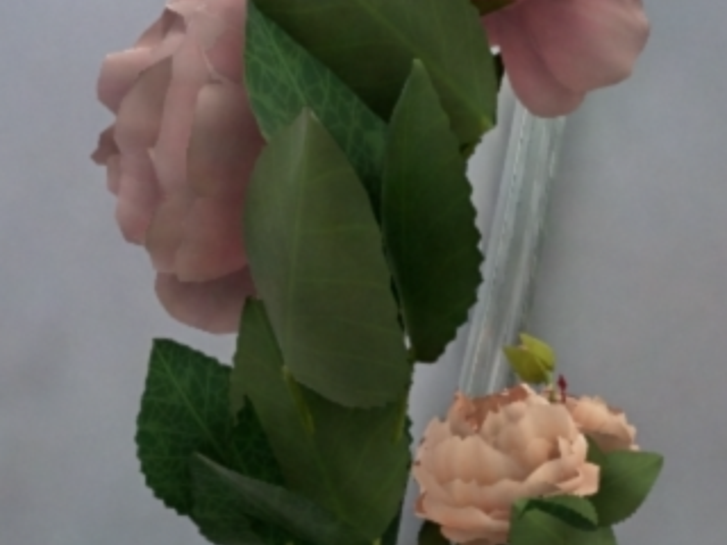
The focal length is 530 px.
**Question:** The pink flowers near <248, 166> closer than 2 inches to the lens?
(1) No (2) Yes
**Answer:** 1

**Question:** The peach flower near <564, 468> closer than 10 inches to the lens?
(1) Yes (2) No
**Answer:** 1

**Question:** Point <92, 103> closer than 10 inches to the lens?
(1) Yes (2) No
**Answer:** 1

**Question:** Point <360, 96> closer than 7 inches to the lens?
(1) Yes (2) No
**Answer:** 1

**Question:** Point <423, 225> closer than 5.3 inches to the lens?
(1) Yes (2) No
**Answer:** 1

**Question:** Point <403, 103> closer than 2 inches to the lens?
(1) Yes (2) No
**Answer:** 2

